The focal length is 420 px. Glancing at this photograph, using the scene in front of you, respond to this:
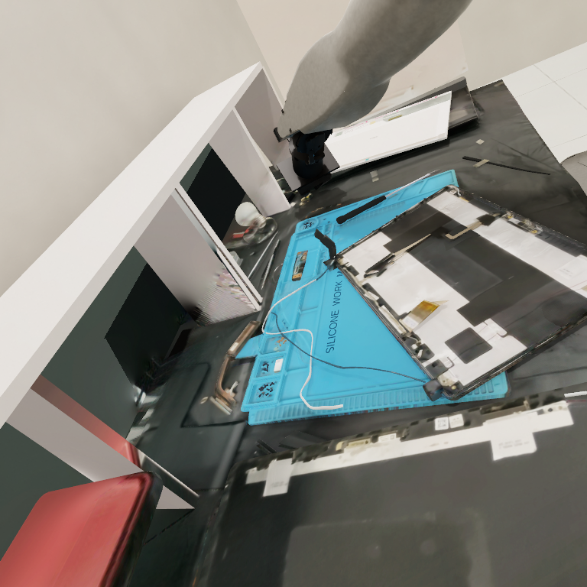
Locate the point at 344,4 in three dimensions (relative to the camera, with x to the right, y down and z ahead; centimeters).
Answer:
(11.1, -63.0, 92.3)

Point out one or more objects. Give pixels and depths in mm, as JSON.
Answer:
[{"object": "white light bulb", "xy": [243, 215], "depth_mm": 883}, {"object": "copper heat sink", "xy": [249, 328], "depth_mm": 644}, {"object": "disassembled laptop lid", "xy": [479, 257], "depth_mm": 533}, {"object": "white laptop panel", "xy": [427, 121], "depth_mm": 848}]

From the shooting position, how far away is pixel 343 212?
30.90 inches

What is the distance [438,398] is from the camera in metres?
0.418

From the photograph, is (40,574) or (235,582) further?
(40,574)

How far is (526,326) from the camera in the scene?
16.93 inches

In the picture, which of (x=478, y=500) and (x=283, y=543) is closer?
(x=478, y=500)

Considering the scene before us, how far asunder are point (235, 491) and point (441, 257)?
0.381m

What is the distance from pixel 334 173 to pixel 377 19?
1.493ft

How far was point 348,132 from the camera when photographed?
0.995 metres

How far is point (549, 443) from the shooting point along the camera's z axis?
276 millimetres

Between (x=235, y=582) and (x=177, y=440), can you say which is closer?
(x=235, y=582)

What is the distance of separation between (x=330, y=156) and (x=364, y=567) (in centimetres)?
68.0

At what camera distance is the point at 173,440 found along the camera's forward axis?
553 mm

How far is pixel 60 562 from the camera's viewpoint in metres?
0.374

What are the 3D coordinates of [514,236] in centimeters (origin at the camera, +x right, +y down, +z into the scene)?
(27.7, -7.1, 53.1)

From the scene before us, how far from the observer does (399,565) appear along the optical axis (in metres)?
0.283

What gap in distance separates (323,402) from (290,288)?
0.801 feet
